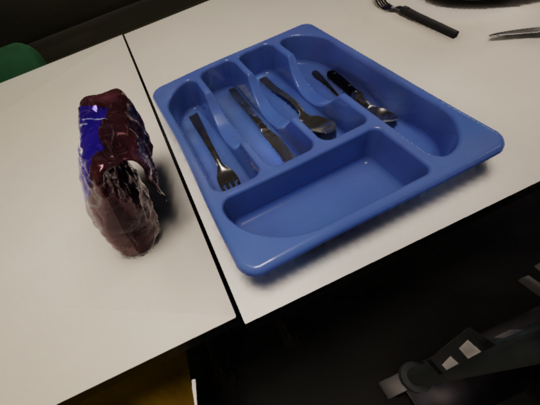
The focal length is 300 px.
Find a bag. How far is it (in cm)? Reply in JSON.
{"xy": [135, 232], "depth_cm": 31.4}
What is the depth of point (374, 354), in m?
0.858
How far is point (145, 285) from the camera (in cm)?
31.9
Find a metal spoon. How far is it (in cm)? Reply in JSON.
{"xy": [312, 123], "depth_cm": 40.7}
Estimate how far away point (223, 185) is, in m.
0.377
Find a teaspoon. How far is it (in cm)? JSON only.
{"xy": [359, 96], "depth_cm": 41.1}
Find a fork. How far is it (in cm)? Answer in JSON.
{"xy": [444, 27], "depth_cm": 46.3}
